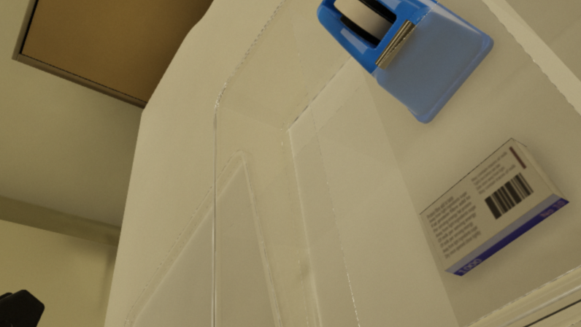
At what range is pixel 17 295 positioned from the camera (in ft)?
0.739

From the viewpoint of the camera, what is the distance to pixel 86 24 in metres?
0.855

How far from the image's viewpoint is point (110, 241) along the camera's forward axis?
5.231 feet

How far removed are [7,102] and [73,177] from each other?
0.980 ft

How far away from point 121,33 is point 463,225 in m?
0.850

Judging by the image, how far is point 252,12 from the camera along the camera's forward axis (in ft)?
1.843

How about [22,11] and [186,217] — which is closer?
[186,217]

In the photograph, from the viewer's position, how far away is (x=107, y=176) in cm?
136.0

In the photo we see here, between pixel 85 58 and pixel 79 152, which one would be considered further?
pixel 79 152

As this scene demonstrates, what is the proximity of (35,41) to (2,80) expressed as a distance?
0.290 meters

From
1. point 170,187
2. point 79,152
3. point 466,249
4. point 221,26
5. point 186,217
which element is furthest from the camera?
point 79,152

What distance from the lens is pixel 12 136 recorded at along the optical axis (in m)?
1.207

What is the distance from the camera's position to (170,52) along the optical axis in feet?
3.020

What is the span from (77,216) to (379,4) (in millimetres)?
1464

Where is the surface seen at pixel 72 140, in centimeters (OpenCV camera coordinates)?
(-60.2, -6.5, 124.1)

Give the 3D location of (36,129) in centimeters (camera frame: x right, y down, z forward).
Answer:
(-67.9, -9.2, 119.8)

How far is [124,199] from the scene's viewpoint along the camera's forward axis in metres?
1.447

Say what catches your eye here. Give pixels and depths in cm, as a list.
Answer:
- staple pack (487,206): 17.9 cm
